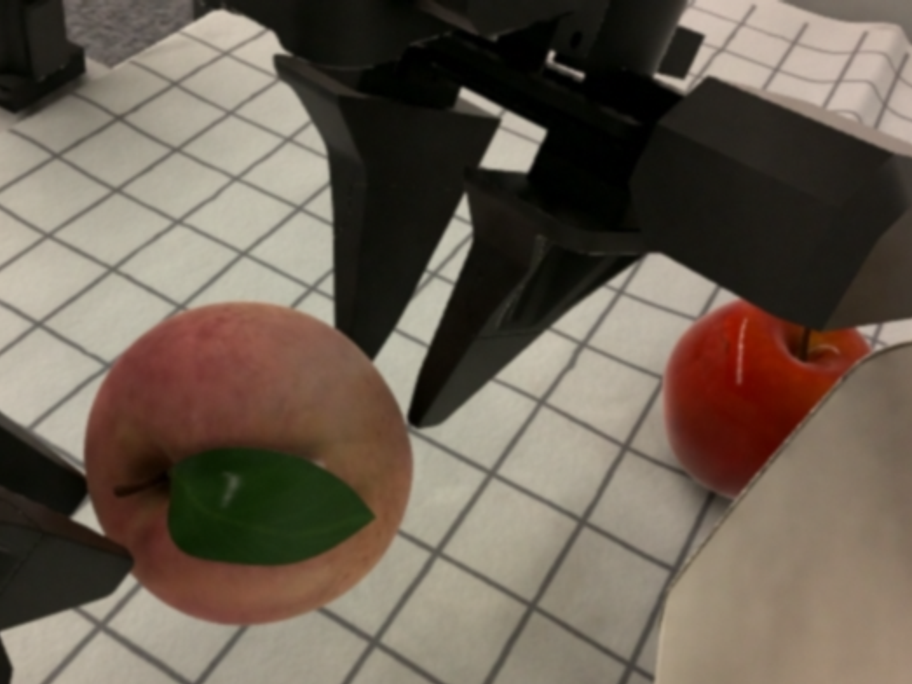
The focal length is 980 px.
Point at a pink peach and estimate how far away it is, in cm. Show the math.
Position in the image: (292, 421)
Endpoints: (156, 324), (338, 597)
Apparent span = √((338 - 156)² + (597 - 324)²) = 328 px
True span ≈ 7.2 cm
Distance = focal length × true span / apparent span = 980 × 7.2 / 328 = 21.5 cm
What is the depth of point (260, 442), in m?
0.200
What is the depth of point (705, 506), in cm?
38.8
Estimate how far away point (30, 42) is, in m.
0.512
